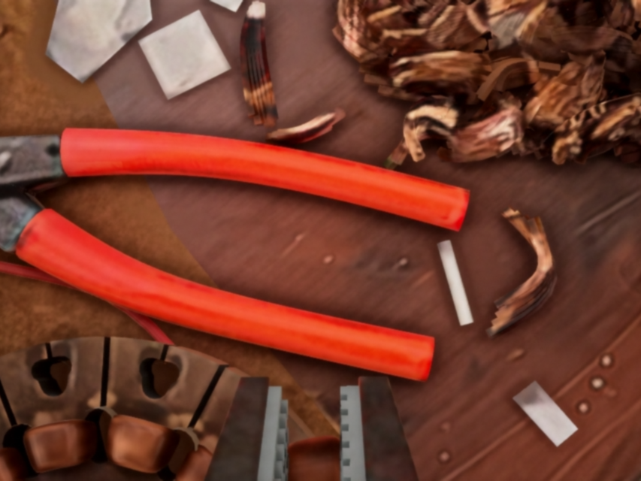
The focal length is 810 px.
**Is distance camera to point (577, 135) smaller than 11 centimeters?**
no

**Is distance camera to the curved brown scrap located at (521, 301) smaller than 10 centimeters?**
no

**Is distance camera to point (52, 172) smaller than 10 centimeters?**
no

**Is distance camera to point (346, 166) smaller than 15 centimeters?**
no

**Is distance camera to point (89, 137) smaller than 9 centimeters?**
no

